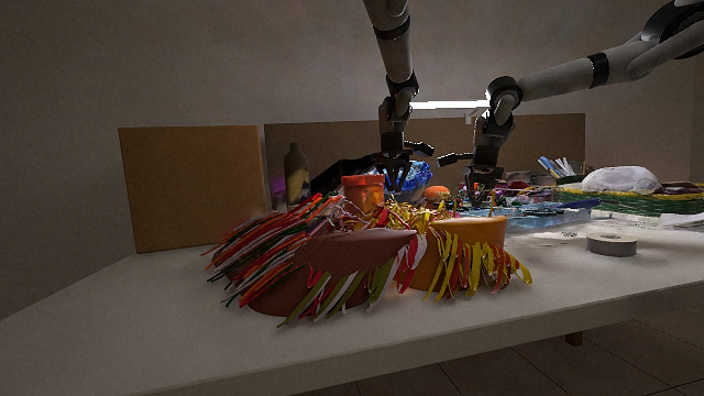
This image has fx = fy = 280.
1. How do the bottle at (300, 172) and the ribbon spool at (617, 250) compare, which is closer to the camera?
The ribbon spool.
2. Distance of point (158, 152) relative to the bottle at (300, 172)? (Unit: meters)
0.366 meters.
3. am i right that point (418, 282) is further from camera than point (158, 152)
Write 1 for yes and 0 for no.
0
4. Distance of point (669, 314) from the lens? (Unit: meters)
1.565 meters.
